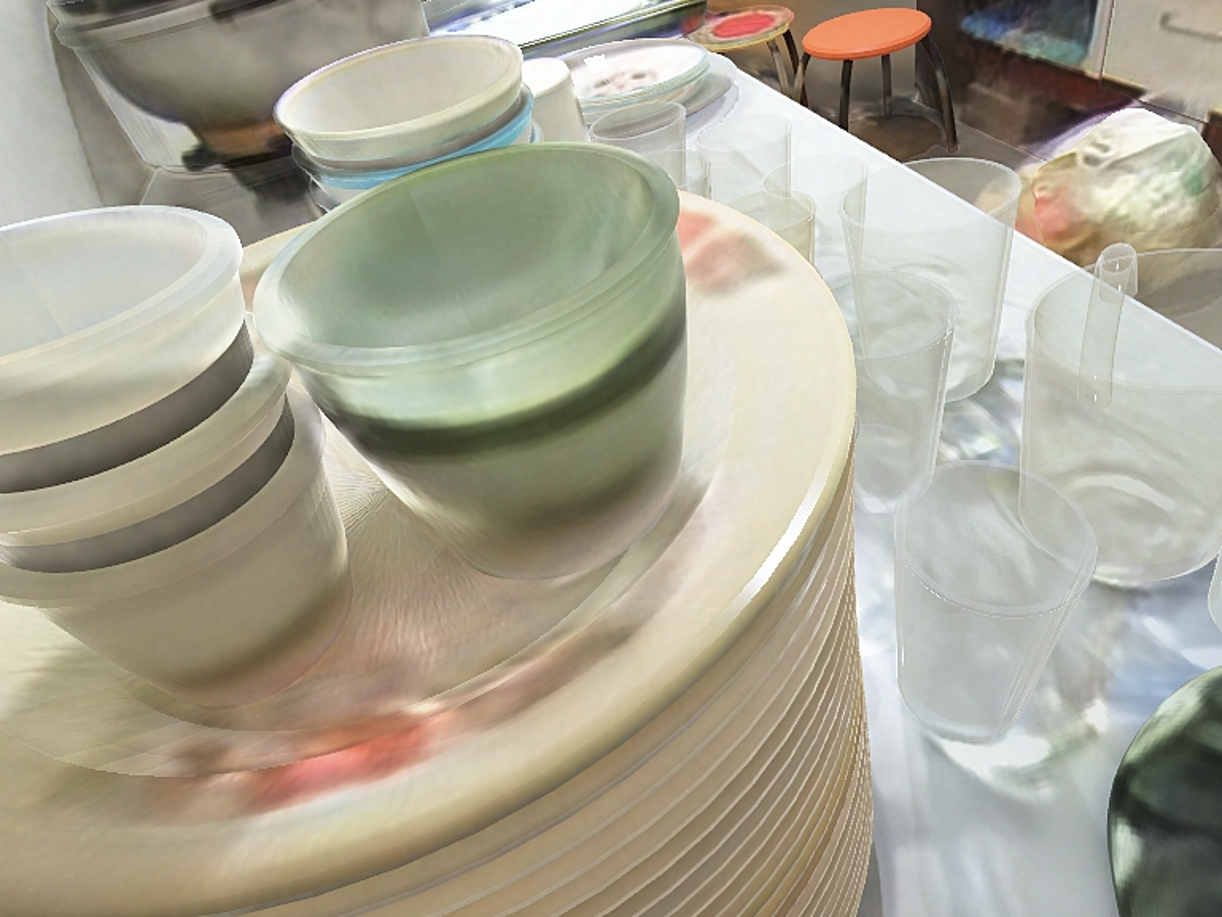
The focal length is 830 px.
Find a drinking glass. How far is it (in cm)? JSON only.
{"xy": [960, 663], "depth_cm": 24.0}
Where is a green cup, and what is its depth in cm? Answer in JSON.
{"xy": [460, 269], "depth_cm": 16.1}
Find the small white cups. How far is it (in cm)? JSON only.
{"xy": [218, 640], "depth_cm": 12.3}
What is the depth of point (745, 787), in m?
0.134
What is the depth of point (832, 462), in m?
0.129
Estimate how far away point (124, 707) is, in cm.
14.3
